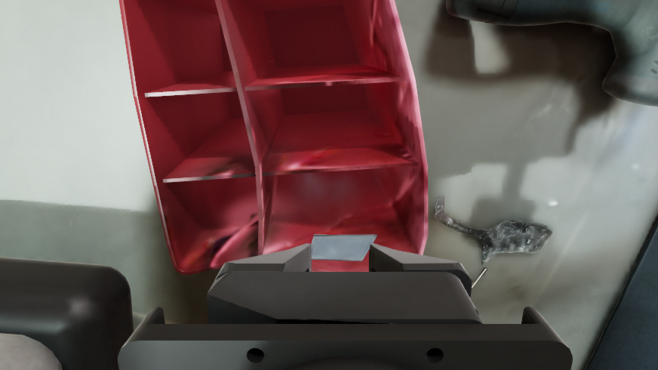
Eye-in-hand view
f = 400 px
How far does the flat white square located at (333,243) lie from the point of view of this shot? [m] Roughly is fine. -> approximately 0.19 m
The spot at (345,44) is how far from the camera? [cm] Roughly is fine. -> approximately 32 cm
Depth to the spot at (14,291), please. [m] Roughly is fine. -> approximately 0.28 m
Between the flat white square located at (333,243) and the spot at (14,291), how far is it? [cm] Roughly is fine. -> approximately 24 cm
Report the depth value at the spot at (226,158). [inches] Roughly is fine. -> approximately 10 in
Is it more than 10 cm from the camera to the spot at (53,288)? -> yes
